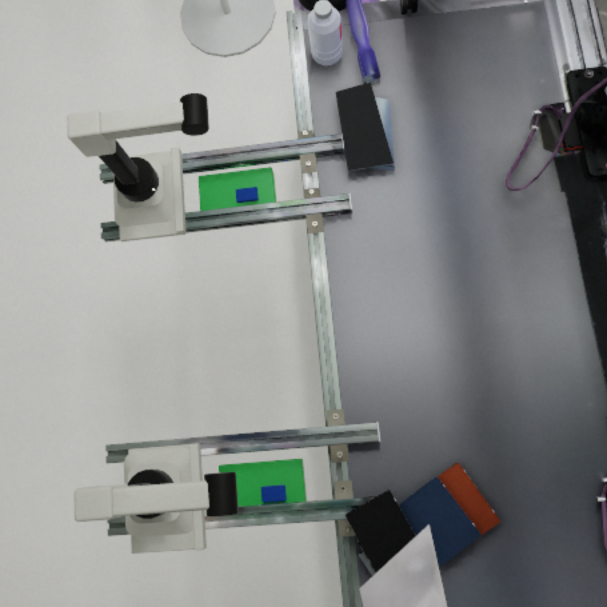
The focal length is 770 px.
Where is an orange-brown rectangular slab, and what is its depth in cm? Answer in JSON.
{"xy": [470, 492], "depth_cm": 119.6}
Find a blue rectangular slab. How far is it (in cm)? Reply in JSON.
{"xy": [422, 511], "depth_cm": 118.6}
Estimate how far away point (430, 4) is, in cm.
145.0
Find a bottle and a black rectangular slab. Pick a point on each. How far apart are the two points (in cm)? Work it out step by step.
Bottle: at (331, 38), depth ≈ 134.5 cm
Black rectangular slab: at (358, 146), depth ≈ 136.2 cm
Difference in the image plane ≈ 19.4 cm
Depth difference = 136.2 - 134.5 = 1.7 cm
Straight-line distance = √(difference in the image plane² + depth difference²) = √(19.4² + 1.7²) = 19.5 cm
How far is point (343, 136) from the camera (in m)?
1.37
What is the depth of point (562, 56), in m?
1.38
